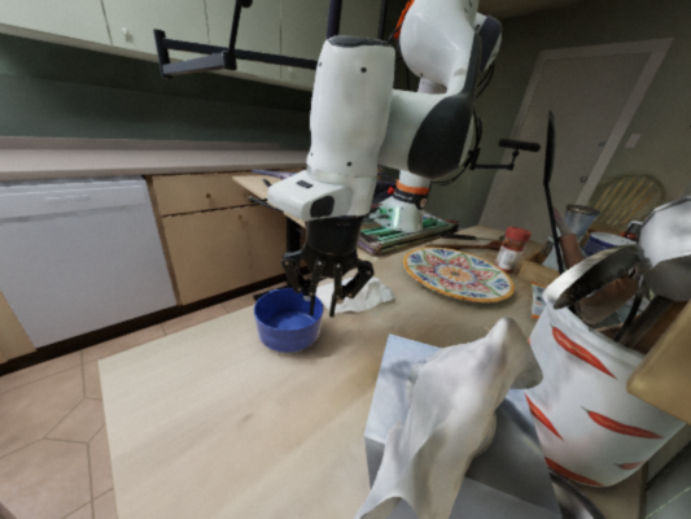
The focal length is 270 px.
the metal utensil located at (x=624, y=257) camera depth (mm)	176
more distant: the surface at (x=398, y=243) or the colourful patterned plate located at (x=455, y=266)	surface at (x=398, y=243)
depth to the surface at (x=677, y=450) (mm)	274
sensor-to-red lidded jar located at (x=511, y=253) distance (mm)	687
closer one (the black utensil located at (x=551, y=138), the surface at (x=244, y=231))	black utensil located at (x=551, y=138)
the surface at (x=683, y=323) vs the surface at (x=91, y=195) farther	surface at (x=91, y=195)
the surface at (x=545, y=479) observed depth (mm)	159
